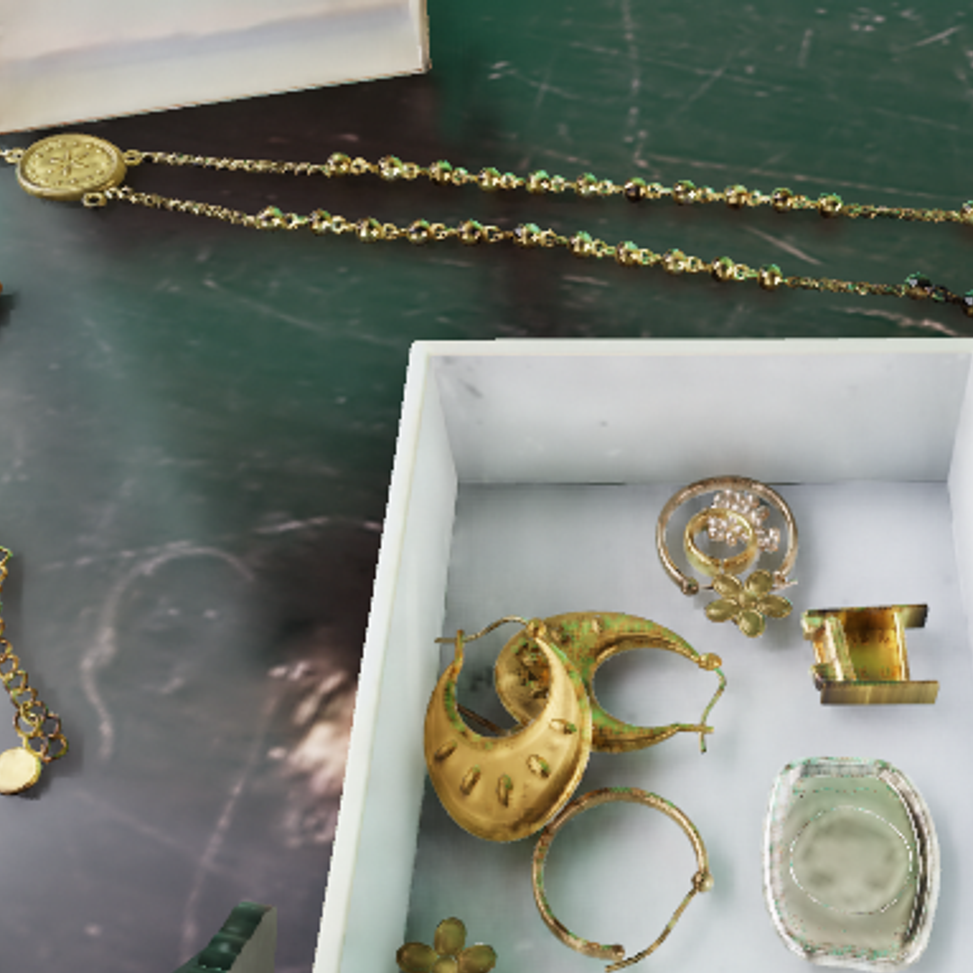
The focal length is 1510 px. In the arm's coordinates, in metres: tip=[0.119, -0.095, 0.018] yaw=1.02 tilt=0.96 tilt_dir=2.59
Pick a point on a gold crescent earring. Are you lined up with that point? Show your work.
Gold crescent earring: pixel (555, 758)
Going straight down, the gripper lands at: (694, 964)
Offset right in the picture ≈ -0.015 m
Offset up in the picture ≈ 0.018 m
Picture right, in the arm's axes = (cos(yaw), sin(yaw)) = (cos(1.02), sin(1.02)) = (0.523, 0.852)
Picture up, in the arm's axes = (-sin(yaw), cos(yaw)) = (-0.852, 0.523)
Move = offset right * picture right + offset up * picture up = -0.015 * (0.523, 0.852) + 0.018 * (-0.852, 0.523) = (-0.023, -0.003) m
Goal = tip + move = (0.119, -0.095) + (-0.023, -0.003) = (0.096, -0.098) m
Distance to move = sqrt((-0.023)^2 + (-0.003)^2) = 0.023 m
Lined up (within 0.02 m)? 0.023 >= 0.02, so no
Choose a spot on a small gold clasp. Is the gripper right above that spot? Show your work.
Small gold clasp: pixel (877, 669)
Going straight down, the gripper lands at: (694, 964)
Offset right in the picture ≈ 0.020 m
Offset up in the picture ≈ 0.032 m
Picture right, in the arm's axes = (cos(yaw), sin(yaw)) = (cos(1.02), sin(1.02)) = (0.523, 0.852)
Picture up, in the arm's axes = (-sin(yaw), cos(yaw)) = (-0.852, 0.523)
Move = offset right * picture right + offset up * picture up = 0.020 * (0.523, 0.852) + 0.032 * (-0.852, 0.523) = (-0.017, 0.034) m
Goal = tip + move = (0.119, -0.095) + (-0.017, 0.034) = (0.102, -0.061) m
Distance to move = sqrt((-0.017)^2 + 0.034^2) = 0.038 m
Lined up (within 0.02 m)? 0.038 >= 0.02, so no
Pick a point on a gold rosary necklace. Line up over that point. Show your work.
Gold rosary necklace: pixel (36, 174)
Going straight down, the gripper lands at: (694, 964)
Offset right in the picture ≈ -0.095 m
Offset up in the picture ≈ 0.119 m
Picture right, in the arm's axes = (cos(yaw), sin(yaw)) = (cos(1.02), sin(1.02)) = (0.523, 0.852)
Picture up, in the arm's axes = (-sin(yaw), cos(yaw)) = (-0.852, 0.523)
Move = offset right * picture right + offset up * picture up = -0.095 * (0.523, 0.852) + 0.119 * (-0.852, 0.523) = (-0.151, -0.019) m
Goal = tip + move = (0.119, -0.095) + (-0.151, -0.019) = (-0.032, -0.114) m
Distance to move = sqrt((-0.151)^2 + (-0.019)^2) = 0.152 m
Already lined up (within 0.02 m)? 0.152 >= 0.02, so no
